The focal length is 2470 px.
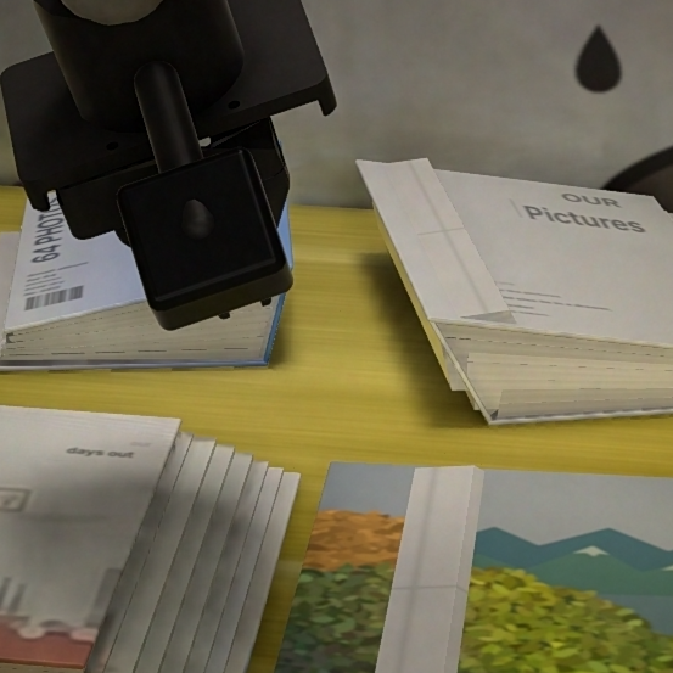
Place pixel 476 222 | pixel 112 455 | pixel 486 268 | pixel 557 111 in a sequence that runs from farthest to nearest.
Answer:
pixel 557 111, pixel 476 222, pixel 486 268, pixel 112 455

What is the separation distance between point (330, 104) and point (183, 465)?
18.0cm

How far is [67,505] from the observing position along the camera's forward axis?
85.2 cm

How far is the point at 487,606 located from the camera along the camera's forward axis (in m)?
0.78

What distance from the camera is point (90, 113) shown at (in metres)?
0.78

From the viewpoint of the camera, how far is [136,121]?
0.77 m

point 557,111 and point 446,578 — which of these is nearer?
point 446,578

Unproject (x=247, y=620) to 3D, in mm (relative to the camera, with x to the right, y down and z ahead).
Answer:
(-30, 94, 822)

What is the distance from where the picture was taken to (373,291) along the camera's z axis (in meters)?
1.09

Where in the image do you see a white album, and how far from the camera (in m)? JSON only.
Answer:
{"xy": [600, 293], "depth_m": 1.001}

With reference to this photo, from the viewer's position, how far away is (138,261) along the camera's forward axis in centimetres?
71.4

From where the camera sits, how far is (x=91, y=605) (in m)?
0.79

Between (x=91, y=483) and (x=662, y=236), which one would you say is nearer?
(x=91, y=483)

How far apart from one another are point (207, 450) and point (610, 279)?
206 mm

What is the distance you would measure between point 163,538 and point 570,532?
0.14m

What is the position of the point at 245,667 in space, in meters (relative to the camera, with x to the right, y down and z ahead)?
(-0.029, 0.106, 0.794)

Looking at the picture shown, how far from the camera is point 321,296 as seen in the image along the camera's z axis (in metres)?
1.09

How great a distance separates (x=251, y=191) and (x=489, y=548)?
0.17 meters
